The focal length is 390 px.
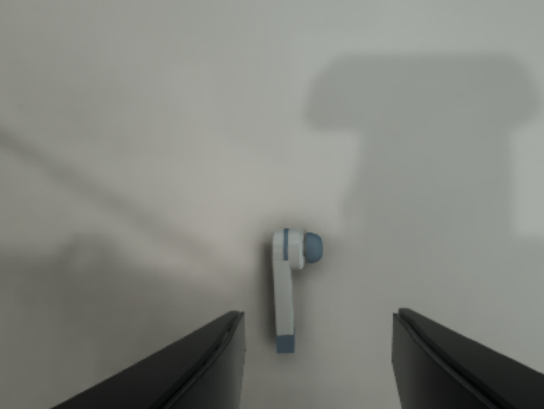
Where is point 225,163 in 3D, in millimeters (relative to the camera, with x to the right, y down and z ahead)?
(-16, -15, 145)

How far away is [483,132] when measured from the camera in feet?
0.446

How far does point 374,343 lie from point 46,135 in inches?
5.58

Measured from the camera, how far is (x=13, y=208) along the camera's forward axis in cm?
15.1

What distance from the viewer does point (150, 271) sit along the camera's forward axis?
14.5cm

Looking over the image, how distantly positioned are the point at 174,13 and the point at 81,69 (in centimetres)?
4.0

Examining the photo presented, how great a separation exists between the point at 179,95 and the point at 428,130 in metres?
0.094

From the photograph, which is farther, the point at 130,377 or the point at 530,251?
the point at 530,251

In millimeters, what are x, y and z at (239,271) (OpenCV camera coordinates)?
(-11, 24, 142)

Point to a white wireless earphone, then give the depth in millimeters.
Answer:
(281,257), 128 millimeters

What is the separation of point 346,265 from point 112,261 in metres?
0.084

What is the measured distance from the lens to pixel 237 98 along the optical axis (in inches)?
5.73

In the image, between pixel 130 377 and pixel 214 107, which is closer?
pixel 130 377

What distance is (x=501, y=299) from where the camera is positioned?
132 mm

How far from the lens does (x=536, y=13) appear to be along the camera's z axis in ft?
0.447

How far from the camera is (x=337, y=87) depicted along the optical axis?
142 mm

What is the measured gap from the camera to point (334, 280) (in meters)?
0.138
